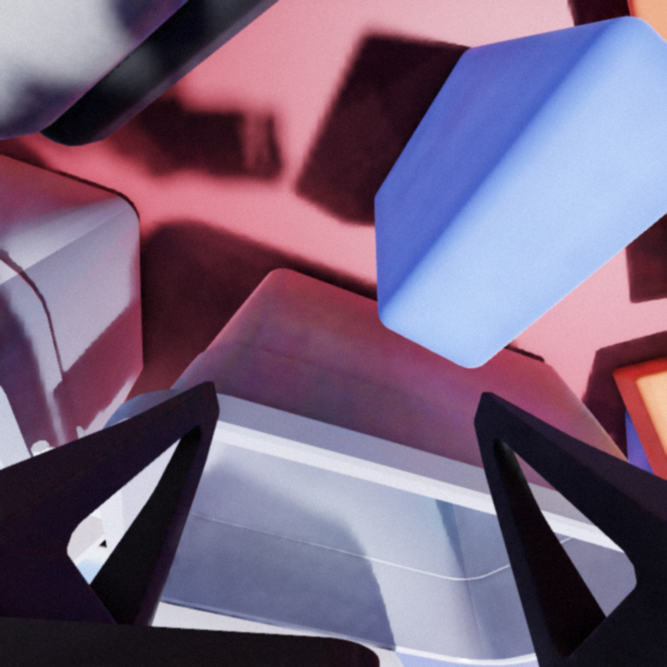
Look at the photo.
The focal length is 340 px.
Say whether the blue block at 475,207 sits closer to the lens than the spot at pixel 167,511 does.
no
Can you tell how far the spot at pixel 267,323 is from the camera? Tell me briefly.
I'd estimate 295 mm.
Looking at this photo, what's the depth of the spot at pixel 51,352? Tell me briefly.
The spot at pixel 51,352 sits about 271 mm away.
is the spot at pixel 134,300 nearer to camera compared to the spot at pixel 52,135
no
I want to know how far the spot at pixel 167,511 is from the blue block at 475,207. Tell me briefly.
Just about 157 mm.
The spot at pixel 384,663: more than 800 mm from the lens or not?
no
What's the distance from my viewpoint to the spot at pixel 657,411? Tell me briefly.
404 mm or so.
